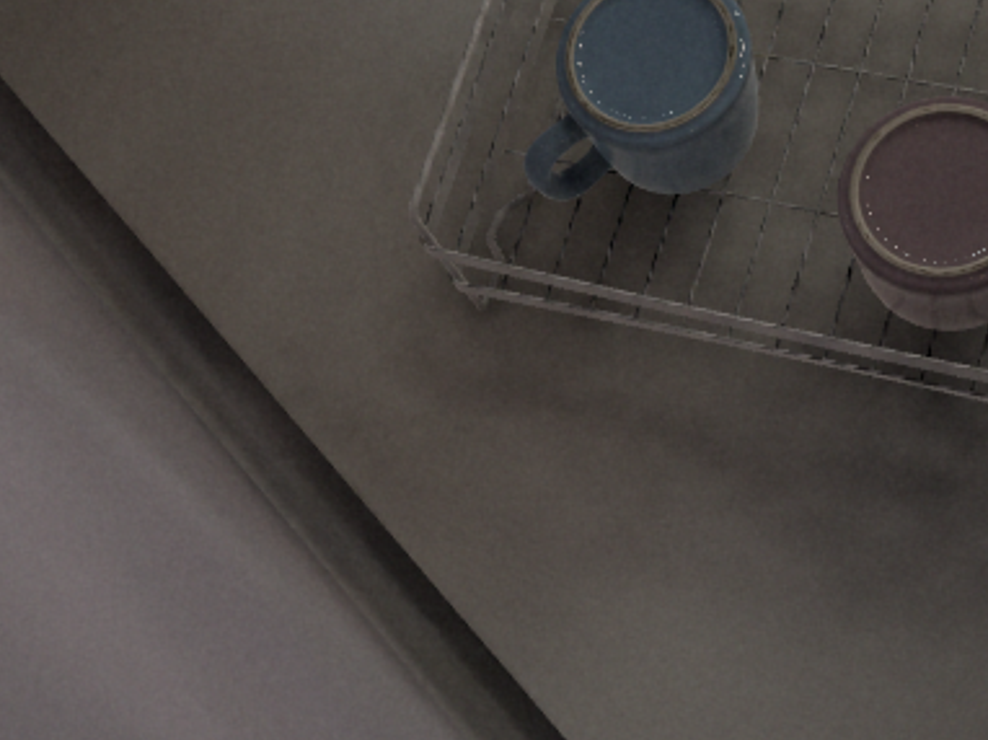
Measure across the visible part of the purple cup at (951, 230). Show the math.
True size: about 12.1 cm
Endpoints: (928, 98), (968, 328)
Apparent size = sqrt((968 - 928)^2 + (328 - 98)^2) = 233 px
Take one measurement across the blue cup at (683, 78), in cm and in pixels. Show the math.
True size: about 10.2 cm
Endpoints: (558, 86), (755, 74)
Apparent size = sqrt((755 - 558)^2 + (86 - 74)^2) = 197 px
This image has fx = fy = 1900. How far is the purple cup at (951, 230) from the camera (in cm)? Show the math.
Depth = focal length * true size / apparent size = 1900 * 12.1 / 233 = 98.7 cm
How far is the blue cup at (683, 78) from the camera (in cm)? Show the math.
Depth = focal length * true size / apparent size = 1900 * 10.2 / 197 = 98.4 cm
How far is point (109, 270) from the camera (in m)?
1.192
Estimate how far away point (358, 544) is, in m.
1.097
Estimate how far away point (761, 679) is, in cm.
100.4
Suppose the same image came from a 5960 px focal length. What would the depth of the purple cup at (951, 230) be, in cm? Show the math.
Depth = focal length * true size / apparent size = 5960 * 12.1 / 233 = 309.5 cm
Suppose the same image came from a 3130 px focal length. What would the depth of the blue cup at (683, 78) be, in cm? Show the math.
Depth = focal length * true size / apparent size = 3130 * 10.2 / 197 = 162.1 cm
